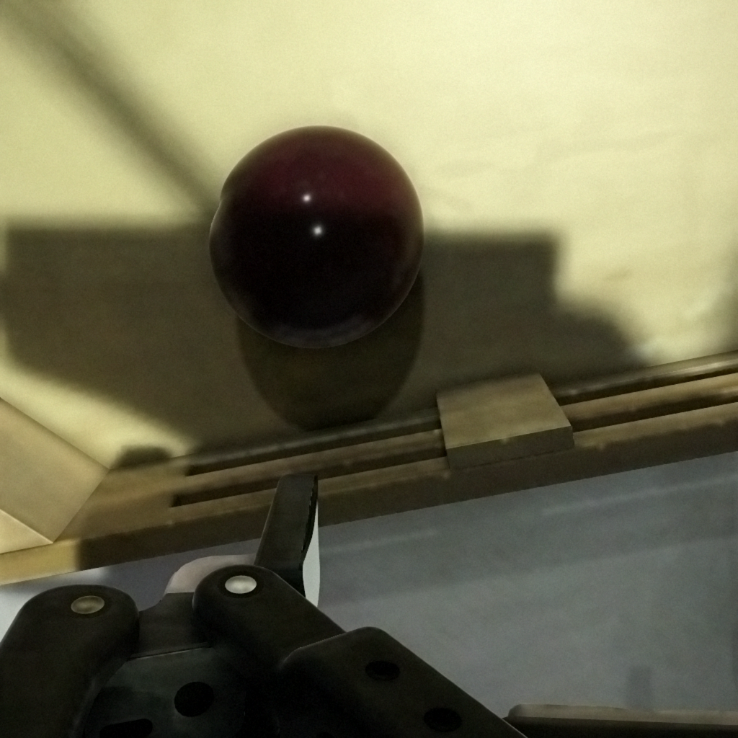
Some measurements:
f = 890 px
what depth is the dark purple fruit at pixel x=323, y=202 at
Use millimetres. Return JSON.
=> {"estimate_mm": 195}
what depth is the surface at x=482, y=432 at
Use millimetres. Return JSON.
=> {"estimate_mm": 216}
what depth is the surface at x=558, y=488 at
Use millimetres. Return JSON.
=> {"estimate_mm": 270}
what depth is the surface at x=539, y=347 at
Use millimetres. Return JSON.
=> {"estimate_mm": 253}
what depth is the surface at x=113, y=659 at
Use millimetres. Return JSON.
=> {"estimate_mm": 102}
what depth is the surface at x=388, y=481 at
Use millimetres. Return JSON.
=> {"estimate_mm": 214}
